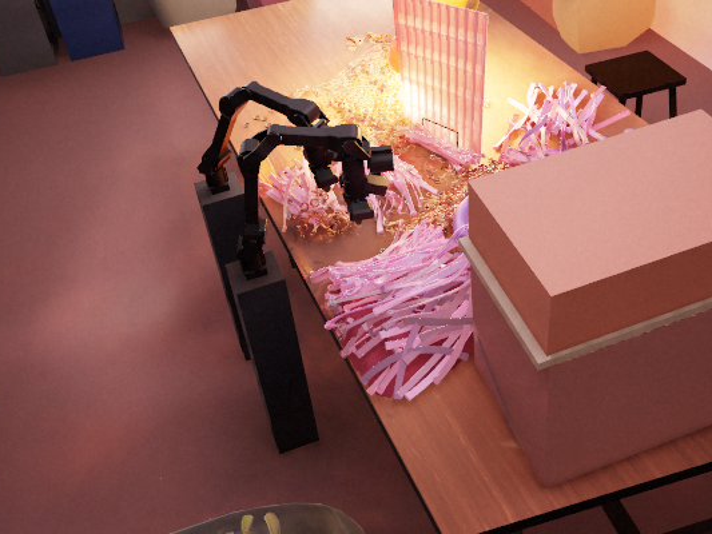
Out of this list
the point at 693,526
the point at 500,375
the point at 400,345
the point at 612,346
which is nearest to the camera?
the point at 612,346

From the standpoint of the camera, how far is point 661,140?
1567 millimetres

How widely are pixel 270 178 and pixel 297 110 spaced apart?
0.44 metres

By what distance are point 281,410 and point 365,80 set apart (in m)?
1.28

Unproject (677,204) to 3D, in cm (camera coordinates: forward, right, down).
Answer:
(141.2, 56.6, -10.9)

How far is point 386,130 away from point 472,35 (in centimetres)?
47.3

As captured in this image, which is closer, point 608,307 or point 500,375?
point 608,307

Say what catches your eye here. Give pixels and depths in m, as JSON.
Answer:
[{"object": "lidded box", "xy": [595, 212], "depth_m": 1.418}, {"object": "thin ribbed slab", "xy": [446, 82], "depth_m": 2.440}]

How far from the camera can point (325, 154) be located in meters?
2.21

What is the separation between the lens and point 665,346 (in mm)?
1450

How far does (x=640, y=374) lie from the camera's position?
4.843 feet

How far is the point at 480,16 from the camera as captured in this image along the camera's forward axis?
7.332 ft

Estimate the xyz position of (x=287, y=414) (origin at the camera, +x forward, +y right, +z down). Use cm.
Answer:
(251.9, -21.8, 47.1)

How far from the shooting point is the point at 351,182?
78.29 inches

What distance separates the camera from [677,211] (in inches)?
55.03

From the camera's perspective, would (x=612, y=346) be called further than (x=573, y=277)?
Yes

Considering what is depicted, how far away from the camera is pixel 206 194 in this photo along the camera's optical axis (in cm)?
253.5

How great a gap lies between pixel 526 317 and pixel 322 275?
743 mm
